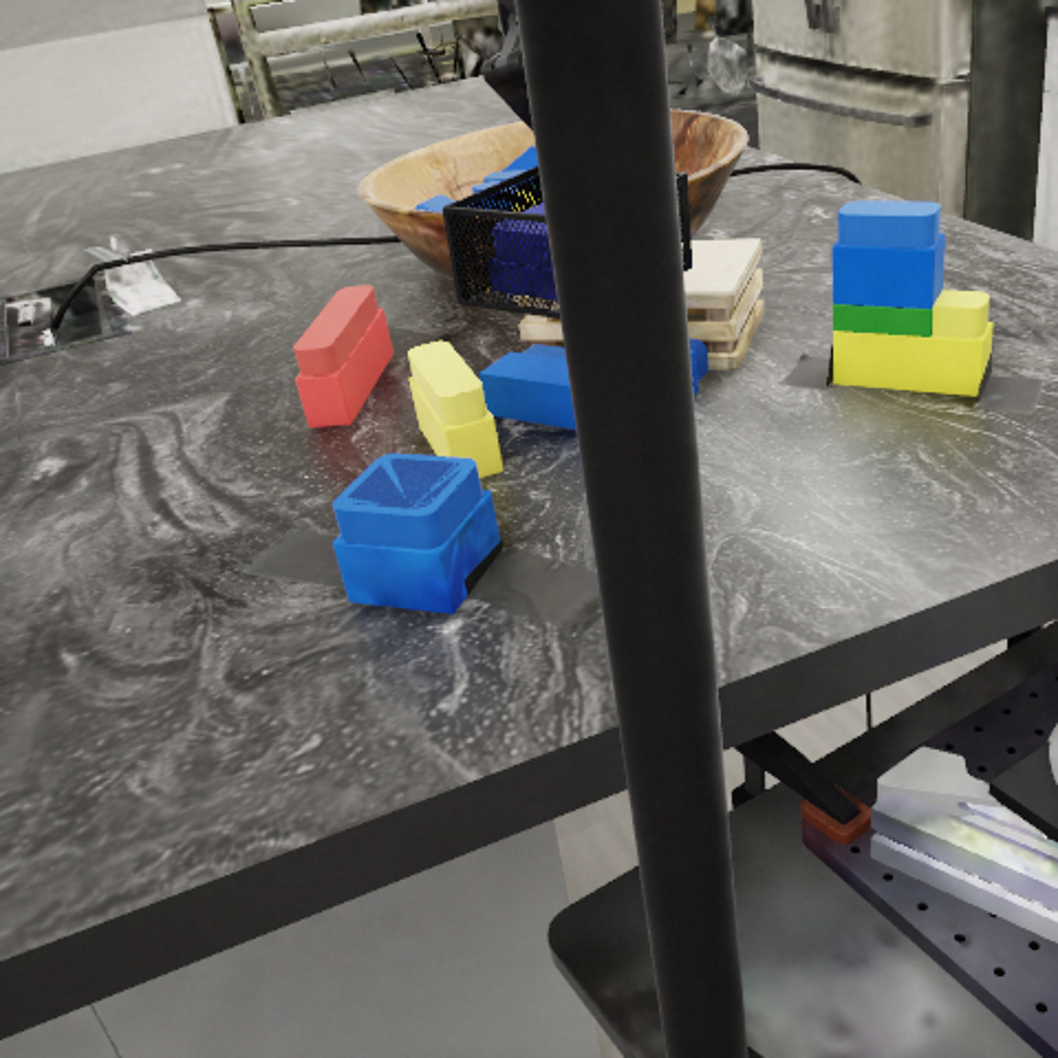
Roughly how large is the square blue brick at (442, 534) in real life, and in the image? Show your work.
Actual size ≈ 8.8 cm
Edges: (339, 534), (499, 534)
Apparent size = 499 − 339 = 160 px
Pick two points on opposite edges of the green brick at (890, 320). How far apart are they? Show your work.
Actual size ≈ 6.2 cm
Edges: (833, 317), (931, 323)
Apparent size = √((931 − 833)² + (323 − 317)²) = 98 px
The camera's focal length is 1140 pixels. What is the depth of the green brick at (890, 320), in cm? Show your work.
Depth = focal length × actual size / apparent size = 1140 × 6.2 / 98 = 72.1 cm
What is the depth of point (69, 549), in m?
0.696
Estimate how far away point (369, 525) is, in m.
0.573
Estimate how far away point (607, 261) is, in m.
0.280
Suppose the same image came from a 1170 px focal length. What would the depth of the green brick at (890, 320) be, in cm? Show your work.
Depth = focal length × actual size / apparent size = 1170 × 6.2 / 98 = 74.0 cm
